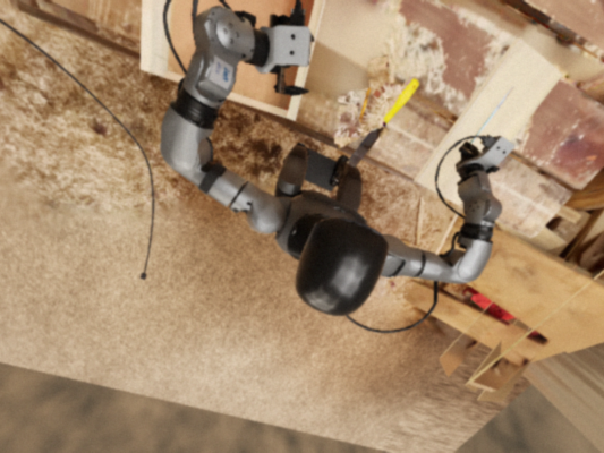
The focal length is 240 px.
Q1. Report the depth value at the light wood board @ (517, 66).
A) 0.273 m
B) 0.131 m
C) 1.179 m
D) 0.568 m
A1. D

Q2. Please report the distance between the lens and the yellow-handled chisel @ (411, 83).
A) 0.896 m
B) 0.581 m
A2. B

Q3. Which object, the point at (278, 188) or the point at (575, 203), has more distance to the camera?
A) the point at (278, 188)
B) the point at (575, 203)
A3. B

